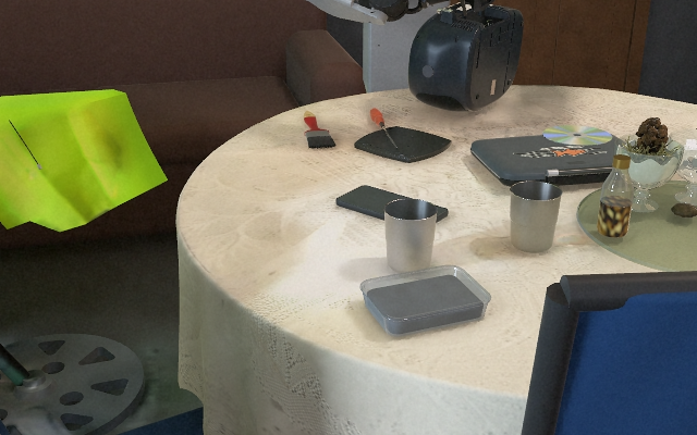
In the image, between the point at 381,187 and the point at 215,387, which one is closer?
the point at 215,387

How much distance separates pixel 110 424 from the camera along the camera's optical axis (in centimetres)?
216.4

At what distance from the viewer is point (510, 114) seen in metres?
1.780

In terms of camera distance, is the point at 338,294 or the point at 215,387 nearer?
the point at 338,294

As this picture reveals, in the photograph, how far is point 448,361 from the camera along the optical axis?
0.972 meters

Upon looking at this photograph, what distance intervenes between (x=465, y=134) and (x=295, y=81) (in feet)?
5.738

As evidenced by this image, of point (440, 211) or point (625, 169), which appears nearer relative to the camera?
point (625, 169)

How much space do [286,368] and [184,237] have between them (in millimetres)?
306

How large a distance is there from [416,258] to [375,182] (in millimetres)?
337

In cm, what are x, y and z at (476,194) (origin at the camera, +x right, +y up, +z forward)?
(20.4, 3.7, 140.8)

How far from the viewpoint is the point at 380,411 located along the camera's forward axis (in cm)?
98.6

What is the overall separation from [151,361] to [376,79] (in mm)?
1027

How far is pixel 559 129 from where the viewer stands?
1.590 m

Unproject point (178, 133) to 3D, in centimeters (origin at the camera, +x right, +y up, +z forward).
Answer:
(-56.5, 28.0, 292.8)

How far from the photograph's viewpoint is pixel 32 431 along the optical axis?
2124mm

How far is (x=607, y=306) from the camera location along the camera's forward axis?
25.73 inches

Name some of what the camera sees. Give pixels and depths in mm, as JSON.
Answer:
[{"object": "red handled paint brush", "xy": [315, 141], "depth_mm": 1596}, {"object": "plastic box", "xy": [400, 302], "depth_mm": 1037}, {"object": "dark flat panel", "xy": [405, 152], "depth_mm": 1547}, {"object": "silver metal cup", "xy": [528, 227], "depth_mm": 1192}, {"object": "small glass bottle", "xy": [616, 198], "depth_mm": 1211}]

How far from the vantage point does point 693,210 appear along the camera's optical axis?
4.240 feet
